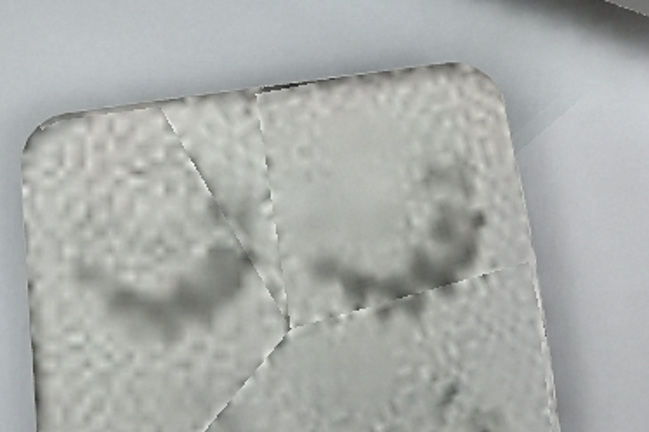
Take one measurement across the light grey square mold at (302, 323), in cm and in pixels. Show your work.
Real size ≈ 7.8 cm
Edge pixels: (29, 339), (543, 309)
Size in pixels = √((543 − 29)² + (339 − 309)²) = 515 px
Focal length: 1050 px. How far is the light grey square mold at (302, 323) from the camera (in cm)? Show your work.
Distance = focal length × real size ÷ size in pixels = 1050 × 7.8 ÷ 515 = 15.9 cm
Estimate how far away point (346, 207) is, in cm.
16.1
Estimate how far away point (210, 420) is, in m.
0.160
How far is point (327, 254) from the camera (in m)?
0.160
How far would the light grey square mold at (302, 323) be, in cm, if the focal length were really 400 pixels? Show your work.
Distance = focal length × real size ÷ size in pixels = 400 × 7.8 ÷ 515 = 6.1 cm
